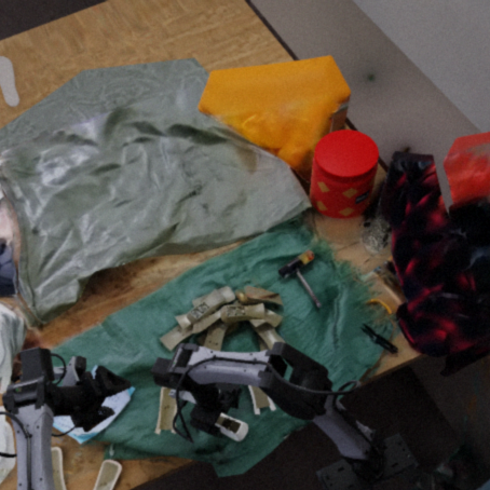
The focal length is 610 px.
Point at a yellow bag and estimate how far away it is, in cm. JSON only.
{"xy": [249, 107], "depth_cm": 175.2}
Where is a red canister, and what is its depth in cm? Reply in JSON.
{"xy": [346, 149], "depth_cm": 160.1}
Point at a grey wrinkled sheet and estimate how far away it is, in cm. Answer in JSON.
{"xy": [123, 132], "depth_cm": 196.2}
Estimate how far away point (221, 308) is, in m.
1.558
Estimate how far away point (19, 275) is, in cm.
170.3
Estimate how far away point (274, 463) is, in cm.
210.7
